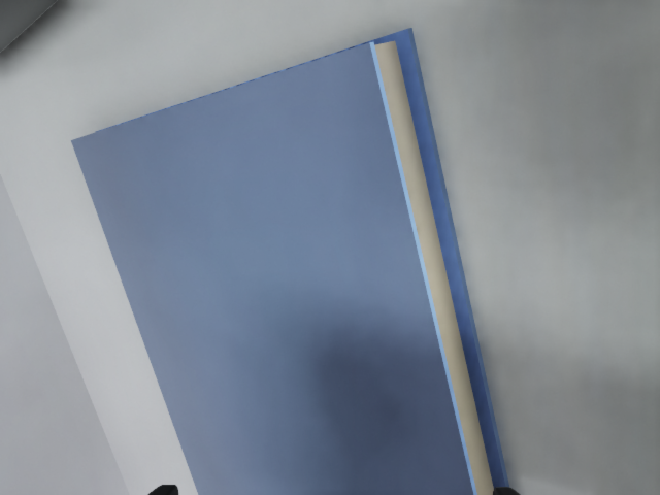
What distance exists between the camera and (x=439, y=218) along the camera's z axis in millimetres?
132

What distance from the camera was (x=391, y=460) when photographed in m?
0.158

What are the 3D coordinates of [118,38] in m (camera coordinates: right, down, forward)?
(-0.069, -0.068, 0.197)

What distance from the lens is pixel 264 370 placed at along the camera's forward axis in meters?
0.185

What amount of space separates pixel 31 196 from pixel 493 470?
0.834ft

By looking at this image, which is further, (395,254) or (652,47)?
(395,254)

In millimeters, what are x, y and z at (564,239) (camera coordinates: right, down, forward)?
(45, -1, 116)

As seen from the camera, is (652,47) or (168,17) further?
(168,17)

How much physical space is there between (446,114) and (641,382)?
0.064 meters

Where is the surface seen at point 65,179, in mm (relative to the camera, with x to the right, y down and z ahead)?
(-115, -29, 265)

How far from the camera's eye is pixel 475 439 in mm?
144

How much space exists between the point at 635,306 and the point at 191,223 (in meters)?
0.123

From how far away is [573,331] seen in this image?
121 millimetres

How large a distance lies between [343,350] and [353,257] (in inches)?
1.10

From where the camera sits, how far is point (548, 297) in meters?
0.122

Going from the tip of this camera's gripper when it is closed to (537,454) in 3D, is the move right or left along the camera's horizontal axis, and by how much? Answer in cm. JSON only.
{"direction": "right", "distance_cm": 4.6}

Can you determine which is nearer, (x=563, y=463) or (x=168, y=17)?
(x=563, y=463)

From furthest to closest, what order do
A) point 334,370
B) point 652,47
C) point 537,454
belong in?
1. point 334,370
2. point 537,454
3. point 652,47

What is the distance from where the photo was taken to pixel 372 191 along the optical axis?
12.9 centimetres

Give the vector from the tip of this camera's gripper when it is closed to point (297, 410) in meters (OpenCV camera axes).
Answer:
(-0.010, 0.001, 0.073)

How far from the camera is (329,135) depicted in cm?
13.2

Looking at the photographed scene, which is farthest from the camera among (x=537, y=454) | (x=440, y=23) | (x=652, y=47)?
(x=537, y=454)

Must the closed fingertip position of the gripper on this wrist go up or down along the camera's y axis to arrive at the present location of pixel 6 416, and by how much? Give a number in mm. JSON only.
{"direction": "down", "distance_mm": 42}

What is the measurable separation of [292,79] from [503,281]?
0.063 metres

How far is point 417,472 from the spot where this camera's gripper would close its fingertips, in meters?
0.051

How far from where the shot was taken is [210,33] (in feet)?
0.540
